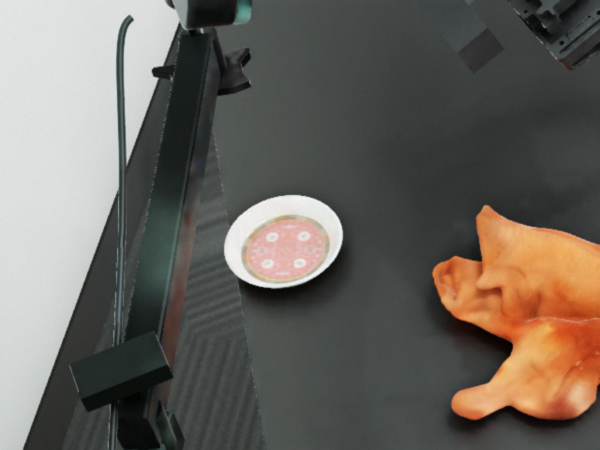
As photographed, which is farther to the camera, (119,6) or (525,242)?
(119,6)

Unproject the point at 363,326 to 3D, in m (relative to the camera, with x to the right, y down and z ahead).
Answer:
(0.044, 0.070, 1.054)

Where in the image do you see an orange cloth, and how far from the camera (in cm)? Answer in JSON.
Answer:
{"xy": [543, 274], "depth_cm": 101.4}

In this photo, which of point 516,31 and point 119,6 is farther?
point 119,6

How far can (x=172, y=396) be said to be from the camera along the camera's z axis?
209.6 cm

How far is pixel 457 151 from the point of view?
45.21 inches

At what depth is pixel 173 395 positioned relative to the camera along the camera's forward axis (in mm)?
2097

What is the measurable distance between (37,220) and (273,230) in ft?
2.936

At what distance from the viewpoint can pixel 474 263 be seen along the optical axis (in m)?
1.054

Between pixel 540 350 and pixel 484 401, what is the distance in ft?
0.161

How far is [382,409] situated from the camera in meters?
1.005

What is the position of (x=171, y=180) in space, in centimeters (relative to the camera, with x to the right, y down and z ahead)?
(-7.0, -2.4, 83.3)

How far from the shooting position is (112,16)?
2177mm

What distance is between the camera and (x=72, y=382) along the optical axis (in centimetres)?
208.4

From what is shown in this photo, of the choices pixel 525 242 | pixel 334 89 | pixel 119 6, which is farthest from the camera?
pixel 119 6

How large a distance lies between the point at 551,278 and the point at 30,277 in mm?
1067

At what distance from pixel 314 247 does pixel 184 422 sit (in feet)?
3.302

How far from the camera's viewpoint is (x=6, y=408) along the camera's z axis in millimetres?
1895
